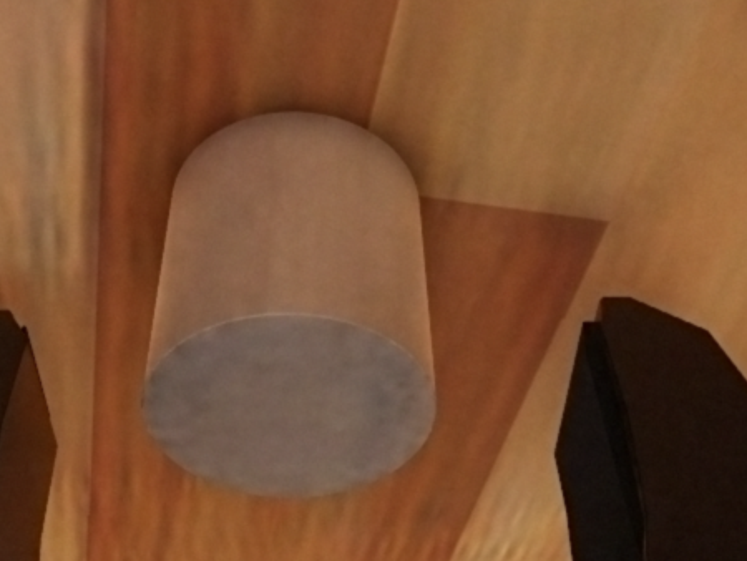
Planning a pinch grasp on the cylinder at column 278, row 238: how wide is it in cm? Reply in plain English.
About 2.7 centimetres across.
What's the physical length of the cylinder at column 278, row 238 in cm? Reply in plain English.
Looks like 4.0 centimetres.
